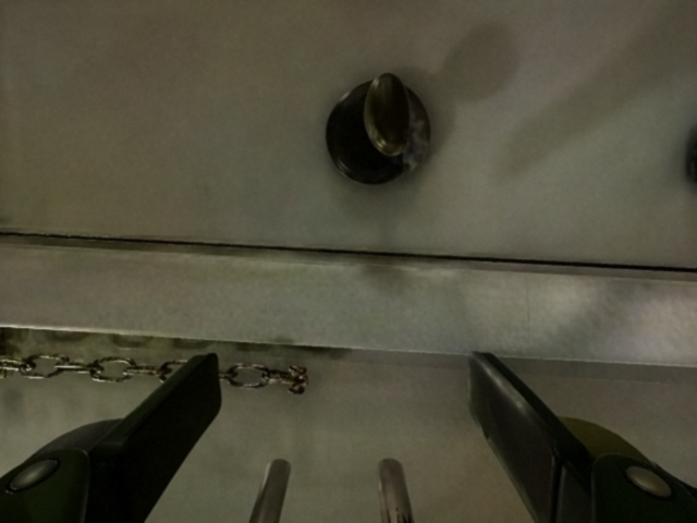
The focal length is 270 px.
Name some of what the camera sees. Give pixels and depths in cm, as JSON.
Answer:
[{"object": "door chain link", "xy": [23, 372], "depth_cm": 14.5}]

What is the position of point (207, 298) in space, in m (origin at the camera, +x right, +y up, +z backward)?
(-0.074, -0.019, -0.142)

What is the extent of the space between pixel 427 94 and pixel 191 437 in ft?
0.584

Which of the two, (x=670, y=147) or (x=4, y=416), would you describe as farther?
(x=4, y=416)

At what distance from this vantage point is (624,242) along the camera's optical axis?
5.91 inches

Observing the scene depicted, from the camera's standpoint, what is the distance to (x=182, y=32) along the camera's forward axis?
5.70 inches

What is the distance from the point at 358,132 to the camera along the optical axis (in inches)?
5.32

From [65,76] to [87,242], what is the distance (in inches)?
3.57

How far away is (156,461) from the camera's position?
0.061 meters

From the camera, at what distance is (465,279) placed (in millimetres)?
143

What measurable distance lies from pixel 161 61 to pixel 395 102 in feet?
0.435

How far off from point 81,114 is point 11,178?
55mm

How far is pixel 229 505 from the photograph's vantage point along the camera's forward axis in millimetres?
170

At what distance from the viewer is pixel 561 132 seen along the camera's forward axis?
5.74 inches

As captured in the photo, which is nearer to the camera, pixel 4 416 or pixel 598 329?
pixel 598 329

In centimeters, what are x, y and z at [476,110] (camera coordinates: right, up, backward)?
(6.9, 8.1, -14.6)

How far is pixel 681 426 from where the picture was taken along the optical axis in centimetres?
15.9
